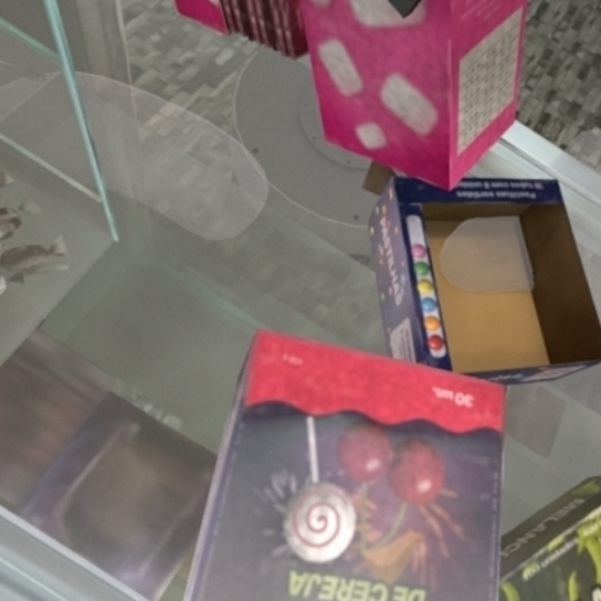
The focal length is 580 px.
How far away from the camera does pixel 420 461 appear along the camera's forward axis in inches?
9.67

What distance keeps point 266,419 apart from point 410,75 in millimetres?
144

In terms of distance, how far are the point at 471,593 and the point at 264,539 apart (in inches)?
3.34

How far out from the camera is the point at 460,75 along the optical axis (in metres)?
0.19

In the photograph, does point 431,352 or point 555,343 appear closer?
point 431,352

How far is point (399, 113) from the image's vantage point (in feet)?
0.71

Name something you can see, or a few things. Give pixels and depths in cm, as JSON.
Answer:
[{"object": "translucent rounded sheet", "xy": [126, 120], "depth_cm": 38.6}, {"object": "empty blue cardboard box", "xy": [402, 217], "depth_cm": 33.7}]

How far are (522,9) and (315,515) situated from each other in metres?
0.21

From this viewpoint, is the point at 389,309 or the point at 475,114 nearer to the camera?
the point at 475,114

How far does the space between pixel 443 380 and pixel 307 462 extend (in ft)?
0.23

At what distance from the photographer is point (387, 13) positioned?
18.8 centimetres

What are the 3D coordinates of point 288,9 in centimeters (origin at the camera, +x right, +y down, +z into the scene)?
(-0.4, -14.4, 28.4)

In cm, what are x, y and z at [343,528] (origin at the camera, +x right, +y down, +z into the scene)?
(1.8, 8.8, 23.2)

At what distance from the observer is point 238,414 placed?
9.47 inches

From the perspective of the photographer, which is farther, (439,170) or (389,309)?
(389,309)

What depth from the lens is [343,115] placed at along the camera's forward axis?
0.789ft

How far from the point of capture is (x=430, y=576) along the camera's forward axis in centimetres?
23.1

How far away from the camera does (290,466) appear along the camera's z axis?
237 millimetres
